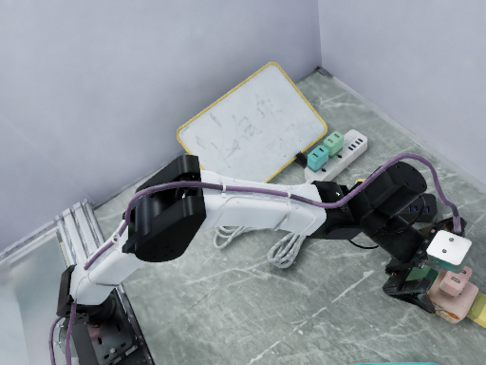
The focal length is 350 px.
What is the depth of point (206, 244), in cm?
76.3
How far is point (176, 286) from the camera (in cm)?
72.6
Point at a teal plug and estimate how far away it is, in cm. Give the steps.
Location: (321, 158)
Endpoints: (308, 168), (327, 149)
Apparent size = sqrt((327 - 308)**2 + (168 - 149)**2) = 27 px
Real size ~ 5.7 cm
Depth = focal length * real size / apparent size = 350 * 5.7 / 27 = 73.9 cm
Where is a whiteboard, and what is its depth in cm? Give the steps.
Location: (243, 150)
Endpoints: (225, 95), (280, 170)
Apparent size = sqrt((280 - 225)**2 + (170 - 95)**2) = 93 px
Real size ~ 21.1 cm
Depth = focal length * real size / apparent size = 350 * 21.1 / 93 = 79.4 cm
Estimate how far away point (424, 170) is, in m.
0.748
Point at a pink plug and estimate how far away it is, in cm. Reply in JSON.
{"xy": [451, 279], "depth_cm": 52.7}
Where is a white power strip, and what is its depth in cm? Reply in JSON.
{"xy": [355, 144], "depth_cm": 78.3}
